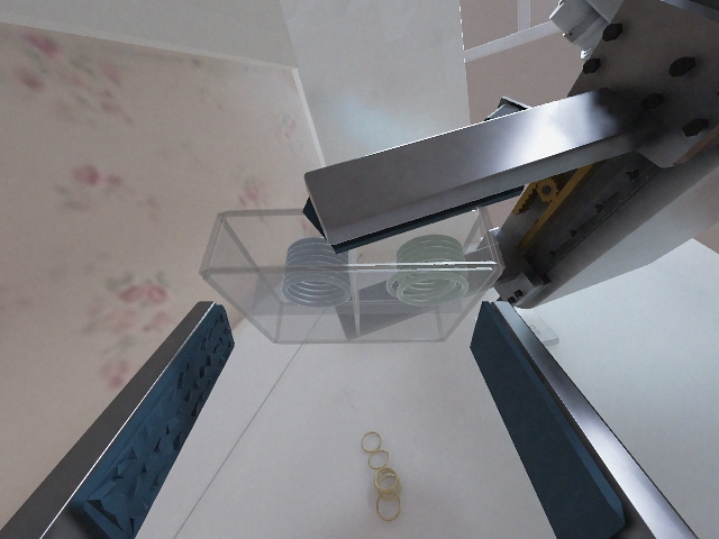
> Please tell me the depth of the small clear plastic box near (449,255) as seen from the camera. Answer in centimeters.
6.5 centimeters
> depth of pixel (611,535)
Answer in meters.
0.045 meters
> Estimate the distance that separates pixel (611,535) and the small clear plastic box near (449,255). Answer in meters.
0.054 meters
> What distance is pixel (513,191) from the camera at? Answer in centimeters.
7.3 centimeters
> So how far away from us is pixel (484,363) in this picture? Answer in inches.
3.4 inches
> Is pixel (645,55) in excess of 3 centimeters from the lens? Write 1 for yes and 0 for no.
1
